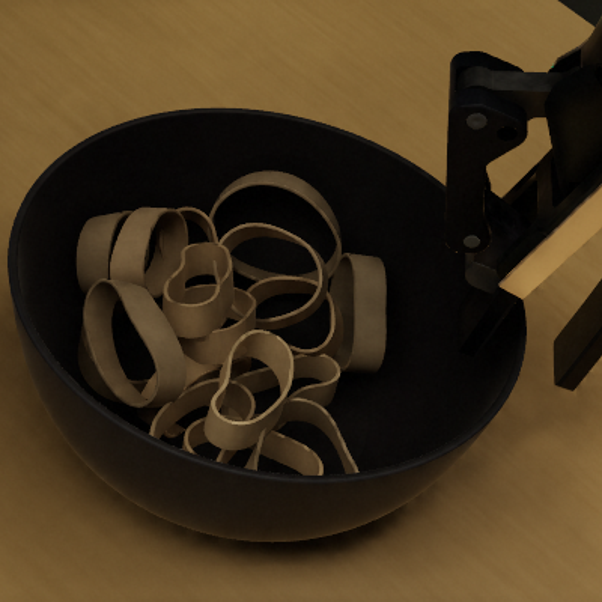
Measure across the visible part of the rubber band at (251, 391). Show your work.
True size ~ 2.3 cm
Edge pixels: (219, 381), (284, 403)
Apparent size = sqrt((284 - 219)**2 + (403 - 381)**2) = 69 px
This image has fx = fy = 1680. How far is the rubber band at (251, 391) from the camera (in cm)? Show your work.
Depth = focal length * true size / apparent size = 1680 * 2.3 / 69 = 56.0 cm
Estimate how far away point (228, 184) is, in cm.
62.3
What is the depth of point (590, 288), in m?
0.693
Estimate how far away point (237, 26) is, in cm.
76.0
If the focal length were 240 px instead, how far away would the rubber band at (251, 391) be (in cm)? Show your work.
Depth = focal length * true size / apparent size = 240 * 2.3 / 69 = 8.0 cm
